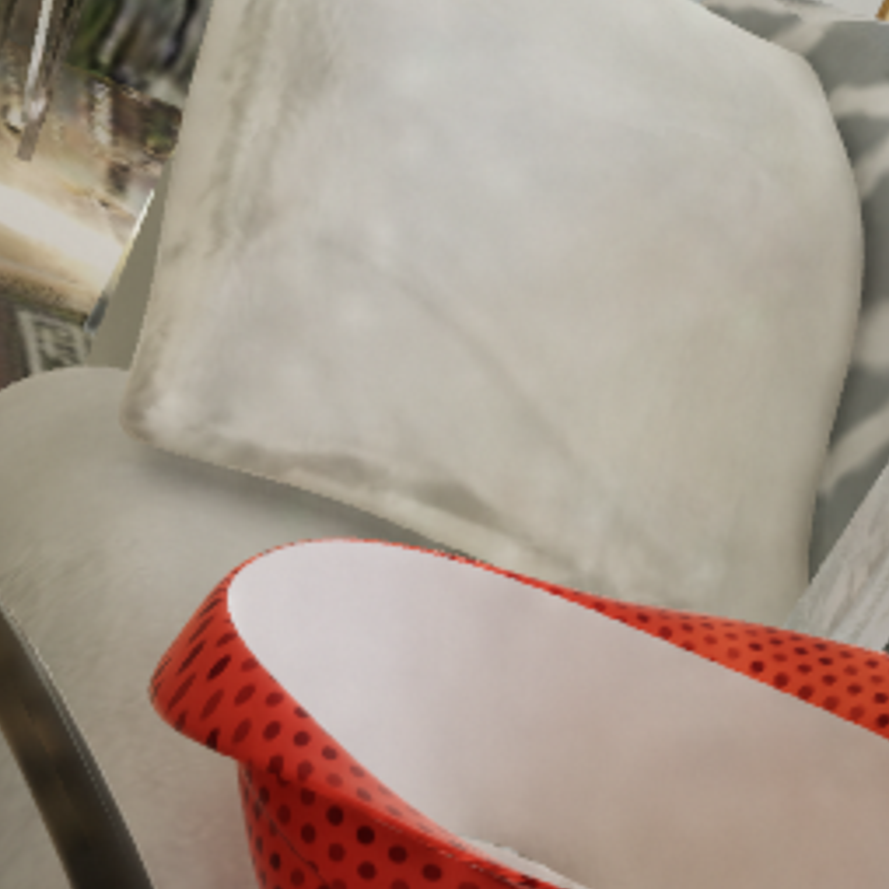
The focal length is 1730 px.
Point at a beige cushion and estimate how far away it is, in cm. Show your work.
Pixel: (572, 225)
Endpoints: (179, 141), (860, 296)
Span in the image = sqrt((860 - 179)^2 + (296 - 141)^2) = 698 px
Physical span ≈ 30.5 cm
Distance = focal length * physical span / span in the image = 1730 * 30.5 / 698 = 75.6 cm
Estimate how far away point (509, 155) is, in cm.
69.2
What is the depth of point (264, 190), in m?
0.667
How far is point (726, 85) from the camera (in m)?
0.757
